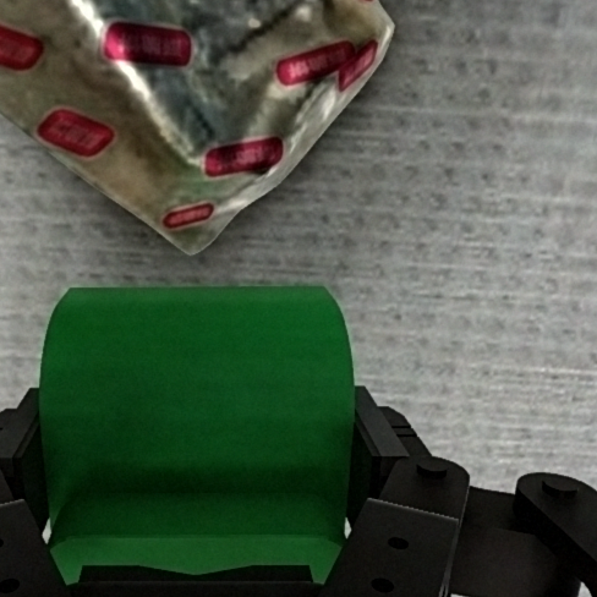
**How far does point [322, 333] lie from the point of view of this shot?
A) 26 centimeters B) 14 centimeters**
B

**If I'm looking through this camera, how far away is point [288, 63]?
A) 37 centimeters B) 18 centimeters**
B

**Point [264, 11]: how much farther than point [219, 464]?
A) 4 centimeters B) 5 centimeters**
B

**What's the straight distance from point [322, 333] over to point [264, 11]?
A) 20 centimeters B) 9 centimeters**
B

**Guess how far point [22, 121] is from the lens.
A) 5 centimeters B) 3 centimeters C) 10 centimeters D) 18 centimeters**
D

